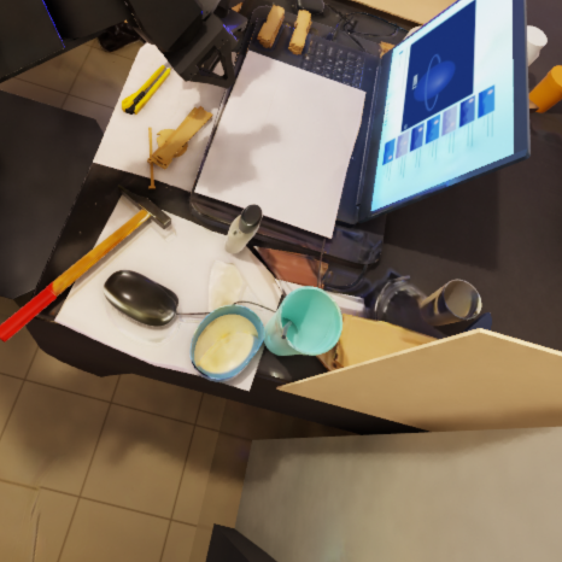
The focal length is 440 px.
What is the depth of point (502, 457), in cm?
44.3
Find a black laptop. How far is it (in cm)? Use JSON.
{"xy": [449, 92], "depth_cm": 62.0}
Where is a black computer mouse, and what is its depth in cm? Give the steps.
Pixel: (136, 304)
Edges: (106, 280), (173, 316)
Size in the image = sqrt((173 - 106)^2 + (316 - 280)^2) = 76 px
Physical size: about 10.1 cm
Depth = focal length * physical size / size in the image = 440 * 10.1 / 76 = 58.5 cm
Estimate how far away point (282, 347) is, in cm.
54.9
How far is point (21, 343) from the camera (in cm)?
132.5
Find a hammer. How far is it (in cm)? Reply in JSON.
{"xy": [7, 328], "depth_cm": 54.7}
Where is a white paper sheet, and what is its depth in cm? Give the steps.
Pixel: (261, 138)
Edges: (220, 120), (348, 164)
Size in the image = sqrt((348 - 220)^2 + (164 - 120)^2) = 135 px
Physical size: about 21.5 cm
Depth = focal length * physical size / size in the image = 440 * 21.5 / 135 = 70.1 cm
